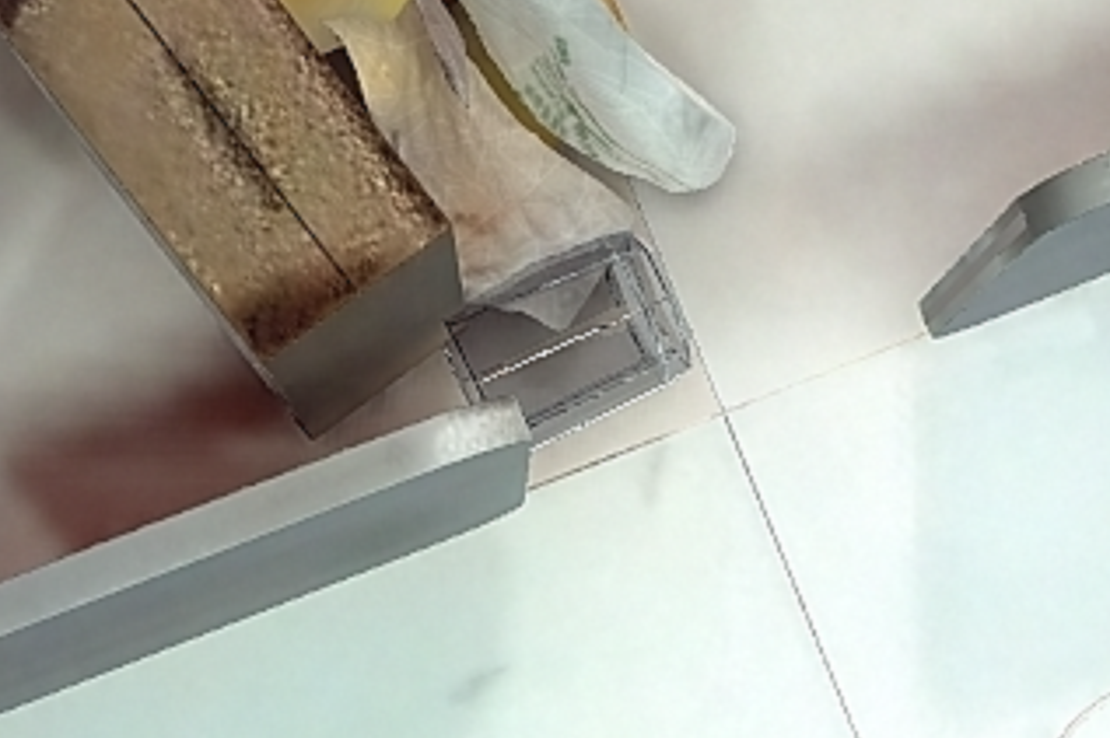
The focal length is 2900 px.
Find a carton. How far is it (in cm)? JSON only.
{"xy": [145, 64], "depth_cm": 108.2}
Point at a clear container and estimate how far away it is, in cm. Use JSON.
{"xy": [611, 323], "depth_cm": 128.8}
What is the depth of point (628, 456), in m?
1.359
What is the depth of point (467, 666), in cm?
134.3
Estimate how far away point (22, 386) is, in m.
1.313
